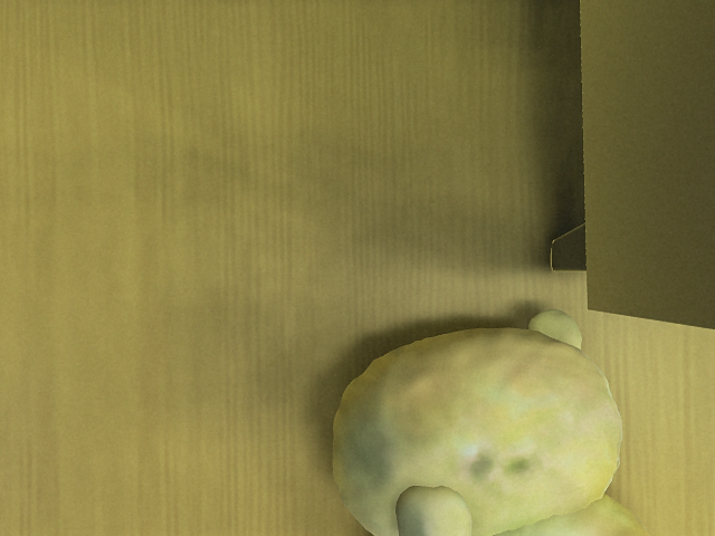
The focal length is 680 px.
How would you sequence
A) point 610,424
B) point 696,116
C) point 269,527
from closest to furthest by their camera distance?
point 696,116, point 610,424, point 269,527

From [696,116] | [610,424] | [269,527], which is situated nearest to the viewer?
[696,116]

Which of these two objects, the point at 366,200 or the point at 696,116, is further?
the point at 366,200

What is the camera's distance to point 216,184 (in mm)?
389

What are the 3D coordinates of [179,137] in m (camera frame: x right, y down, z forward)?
(-0.101, -0.074, 0.389)

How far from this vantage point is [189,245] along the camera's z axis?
38.9 cm

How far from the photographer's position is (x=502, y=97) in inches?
15.34

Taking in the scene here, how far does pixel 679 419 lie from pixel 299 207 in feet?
0.812

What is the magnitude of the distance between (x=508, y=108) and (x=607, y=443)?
0.620 feet

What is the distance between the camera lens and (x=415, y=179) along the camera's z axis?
0.389 metres

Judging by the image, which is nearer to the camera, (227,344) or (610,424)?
(610,424)

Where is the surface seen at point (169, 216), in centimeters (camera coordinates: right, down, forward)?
(-10.7, -3.0, 38.9)

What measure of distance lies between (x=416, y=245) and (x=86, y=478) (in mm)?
229

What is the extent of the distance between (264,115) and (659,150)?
24.0cm

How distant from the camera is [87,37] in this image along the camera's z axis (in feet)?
1.278

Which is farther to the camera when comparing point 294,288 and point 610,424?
point 294,288

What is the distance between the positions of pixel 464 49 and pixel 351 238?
0.125 metres

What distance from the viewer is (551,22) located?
390 millimetres

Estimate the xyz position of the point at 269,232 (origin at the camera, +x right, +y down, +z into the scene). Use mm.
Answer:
(-50, -20, 389)

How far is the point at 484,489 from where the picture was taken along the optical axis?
0.993ft

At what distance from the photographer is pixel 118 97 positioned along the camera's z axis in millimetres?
389

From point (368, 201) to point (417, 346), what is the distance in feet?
0.310

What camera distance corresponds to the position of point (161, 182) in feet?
1.276
